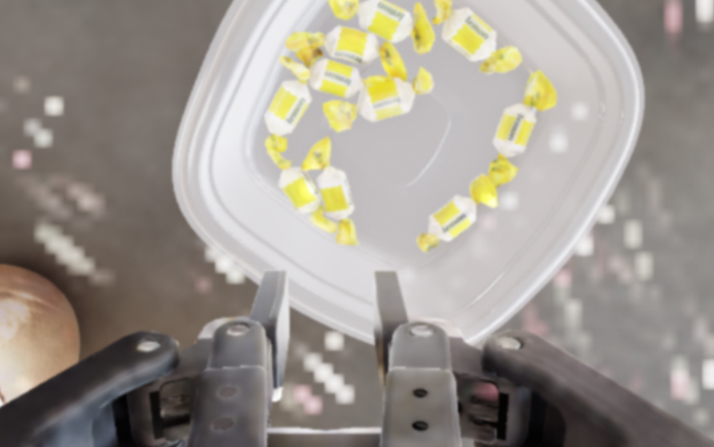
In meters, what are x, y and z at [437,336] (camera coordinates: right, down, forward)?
(0.017, 0.024, 0.125)

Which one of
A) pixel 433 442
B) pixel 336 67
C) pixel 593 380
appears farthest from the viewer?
pixel 336 67

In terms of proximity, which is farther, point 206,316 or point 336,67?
point 206,316

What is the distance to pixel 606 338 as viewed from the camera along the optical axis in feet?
1.104

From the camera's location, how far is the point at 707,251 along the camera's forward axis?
12.77 inches

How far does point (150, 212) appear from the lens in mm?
302

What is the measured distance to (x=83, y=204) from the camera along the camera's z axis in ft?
0.981

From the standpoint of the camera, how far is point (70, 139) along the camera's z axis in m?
0.289

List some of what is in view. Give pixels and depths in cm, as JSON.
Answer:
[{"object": "yellow wrapped sweet", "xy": [470, 42], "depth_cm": 27.1}]

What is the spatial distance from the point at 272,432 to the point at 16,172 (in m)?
0.258

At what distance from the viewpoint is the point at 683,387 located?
1.143 feet

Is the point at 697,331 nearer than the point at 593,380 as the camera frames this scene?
No

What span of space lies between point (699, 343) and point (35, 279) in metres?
0.364

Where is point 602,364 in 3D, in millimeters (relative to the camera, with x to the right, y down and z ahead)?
(143, 83, 341)

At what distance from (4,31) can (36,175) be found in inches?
2.73

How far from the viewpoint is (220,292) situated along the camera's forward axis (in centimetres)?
31.6

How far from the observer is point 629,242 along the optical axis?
32.0cm

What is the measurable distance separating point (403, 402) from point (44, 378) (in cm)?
21.2
